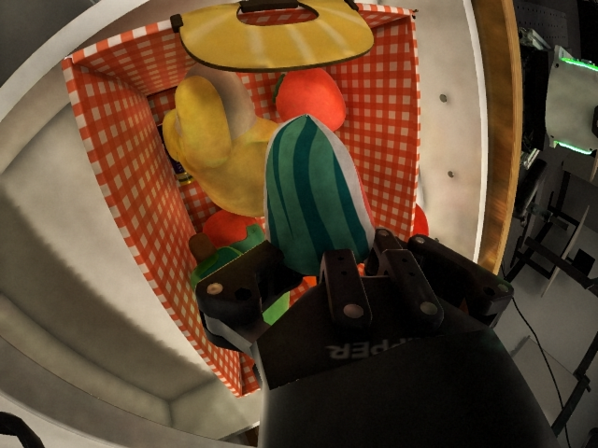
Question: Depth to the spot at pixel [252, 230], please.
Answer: 0.199 m.

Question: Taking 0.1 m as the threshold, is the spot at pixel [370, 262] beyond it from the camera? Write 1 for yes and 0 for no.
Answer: 1

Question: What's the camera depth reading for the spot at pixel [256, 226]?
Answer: 0.203 m.

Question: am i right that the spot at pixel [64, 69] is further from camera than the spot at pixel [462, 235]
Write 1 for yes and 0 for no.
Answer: 0

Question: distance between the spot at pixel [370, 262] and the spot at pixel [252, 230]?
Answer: 0.097 m.

